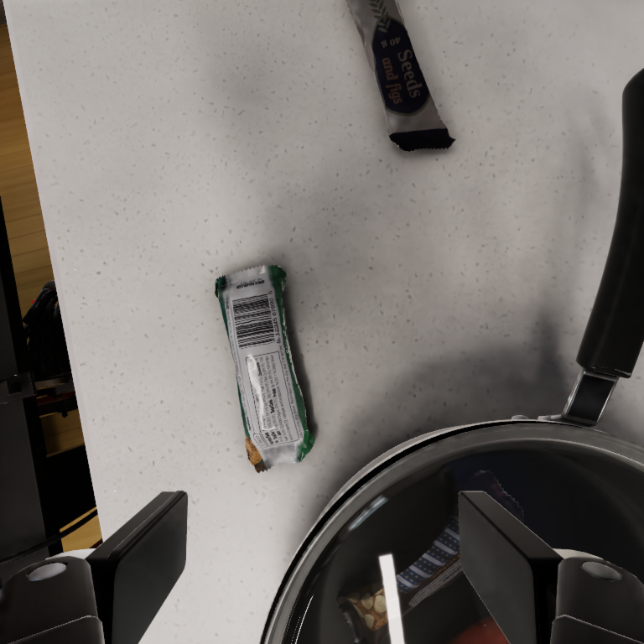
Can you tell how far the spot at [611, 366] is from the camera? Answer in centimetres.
18.0 cm
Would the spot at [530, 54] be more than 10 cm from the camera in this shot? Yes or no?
yes
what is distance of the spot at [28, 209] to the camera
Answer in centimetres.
116.2 cm
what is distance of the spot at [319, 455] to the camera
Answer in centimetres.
24.5 cm
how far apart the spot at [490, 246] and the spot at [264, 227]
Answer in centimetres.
16.3 cm
